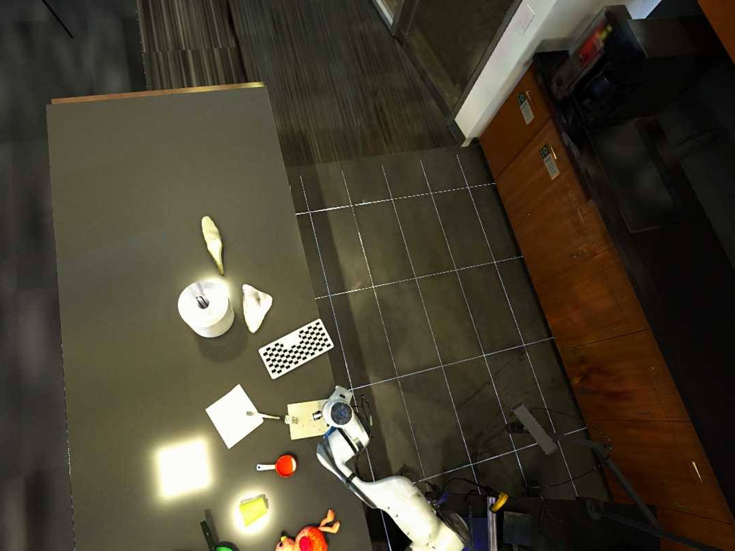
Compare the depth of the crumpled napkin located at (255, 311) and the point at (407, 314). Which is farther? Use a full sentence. As for the crumpled napkin located at (255, 311) and the point at (407, 314), the farther away is the point at (407, 314).
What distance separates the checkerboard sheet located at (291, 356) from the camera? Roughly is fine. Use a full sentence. The camera is separated from the checkerboard sheet located at (291, 356) by 1.7 m.
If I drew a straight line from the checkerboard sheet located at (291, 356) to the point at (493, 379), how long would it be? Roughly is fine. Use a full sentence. Going straight from the checkerboard sheet located at (291, 356) to the point at (493, 379) covers 1.6 m.
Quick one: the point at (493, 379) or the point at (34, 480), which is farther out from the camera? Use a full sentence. Looking at the point at (34, 480) and the point at (493, 379), the one further back is the point at (493, 379).
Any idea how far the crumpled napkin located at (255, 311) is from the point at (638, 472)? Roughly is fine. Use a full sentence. Taking depth into account, the crumpled napkin located at (255, 311) and the point at (638, 472) are 2.3 m apart.
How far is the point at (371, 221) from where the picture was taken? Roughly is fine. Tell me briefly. The depth at the point at (371, 221) is 3.0 m.
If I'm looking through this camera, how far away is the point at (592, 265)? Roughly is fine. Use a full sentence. The picture puts the point at (592, 265) at a depth of 2.4 m.
